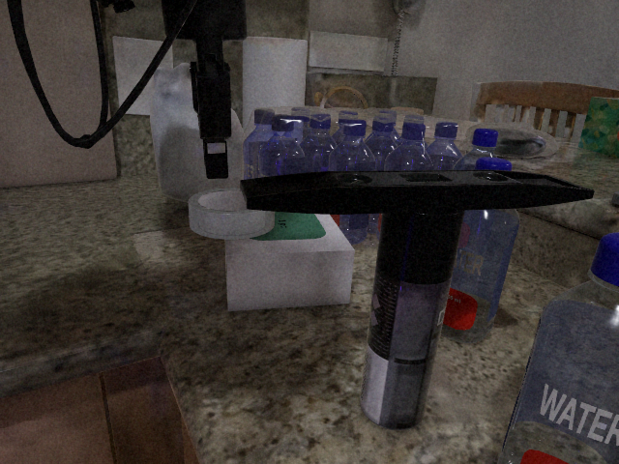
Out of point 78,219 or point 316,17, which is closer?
point 78,219

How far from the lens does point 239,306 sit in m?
0.456

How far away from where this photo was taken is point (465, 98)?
1415mm

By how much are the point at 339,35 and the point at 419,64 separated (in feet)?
0.978

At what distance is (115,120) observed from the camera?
25.6 cm

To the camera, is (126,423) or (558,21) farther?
(558,21)

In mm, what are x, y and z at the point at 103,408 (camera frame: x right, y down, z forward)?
(-219, 188, 457)

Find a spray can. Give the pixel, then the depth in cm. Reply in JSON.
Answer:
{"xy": [408, 305], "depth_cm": 27.9}

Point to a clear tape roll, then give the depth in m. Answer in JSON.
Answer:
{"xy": [238, 222], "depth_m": 0.461}

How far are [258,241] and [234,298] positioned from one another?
2.60 inches

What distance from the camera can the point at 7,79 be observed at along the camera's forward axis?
0.744 m

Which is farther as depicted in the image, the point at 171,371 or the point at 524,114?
the point at 524,114

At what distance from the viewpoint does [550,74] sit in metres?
1.591

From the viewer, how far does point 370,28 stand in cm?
115.0

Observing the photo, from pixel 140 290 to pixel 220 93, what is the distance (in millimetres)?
253

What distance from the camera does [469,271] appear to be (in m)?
0.392

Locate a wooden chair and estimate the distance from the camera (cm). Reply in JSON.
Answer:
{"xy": [528, 95], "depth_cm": 103.7}

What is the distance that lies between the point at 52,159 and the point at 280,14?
57.1cm

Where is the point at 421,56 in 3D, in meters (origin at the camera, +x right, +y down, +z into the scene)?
(0.329, -0.517, 1.265)

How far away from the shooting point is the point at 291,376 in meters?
0.370
